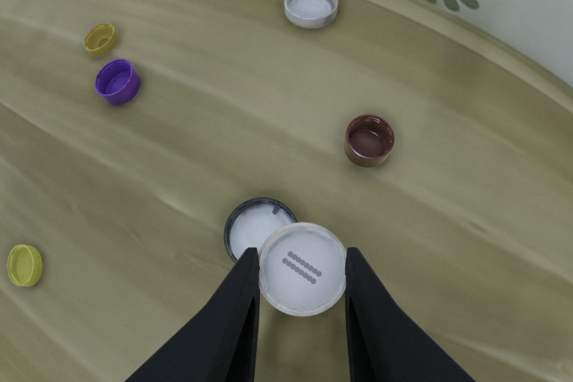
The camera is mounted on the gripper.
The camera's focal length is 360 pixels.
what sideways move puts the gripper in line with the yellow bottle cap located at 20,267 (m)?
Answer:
left 0.210 metres
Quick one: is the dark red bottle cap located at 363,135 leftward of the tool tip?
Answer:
no
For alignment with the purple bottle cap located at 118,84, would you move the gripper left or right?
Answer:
left
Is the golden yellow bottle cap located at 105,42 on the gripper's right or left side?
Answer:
left
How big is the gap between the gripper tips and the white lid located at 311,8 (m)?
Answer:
0.217 metres
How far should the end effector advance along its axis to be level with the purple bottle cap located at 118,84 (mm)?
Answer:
166 millimetres
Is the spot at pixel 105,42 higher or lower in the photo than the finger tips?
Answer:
higher
